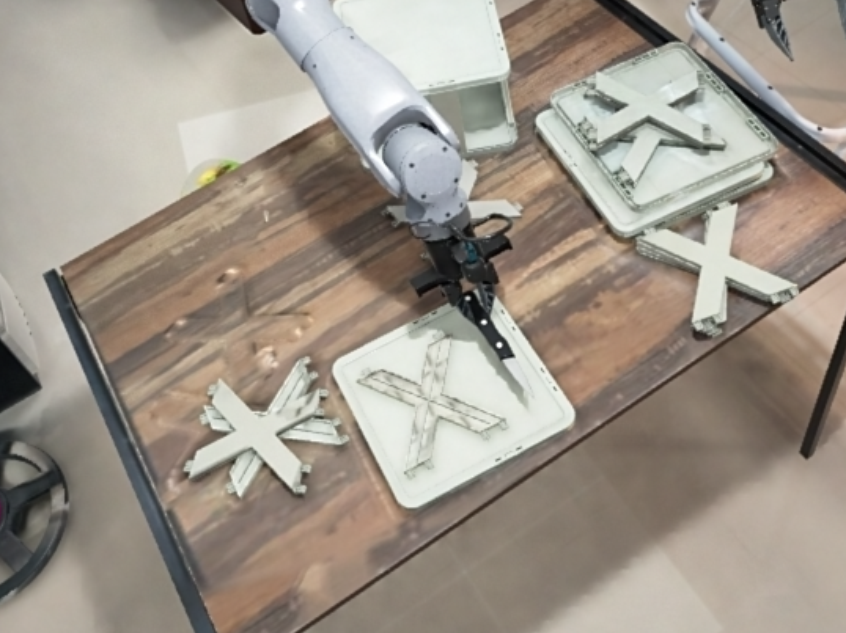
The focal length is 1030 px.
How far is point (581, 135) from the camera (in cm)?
156.0
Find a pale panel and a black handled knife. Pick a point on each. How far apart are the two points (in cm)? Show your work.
Pale panel: pixel (486, 388), depth ≈ 136.8 cm
Black handled knife: pixel (508, 354), depth ≈ 133.7 cm
Gap in the image plane ≈ 5.7 cm
Depth gap = 136.8 - 133.7 = 3.1 cm
Straight-line distance = √(gap in the image plane² + depth gap²) = √(5.7² + 3.1²) = 6.5 cm
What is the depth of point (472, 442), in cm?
132.3
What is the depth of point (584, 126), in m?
1.559
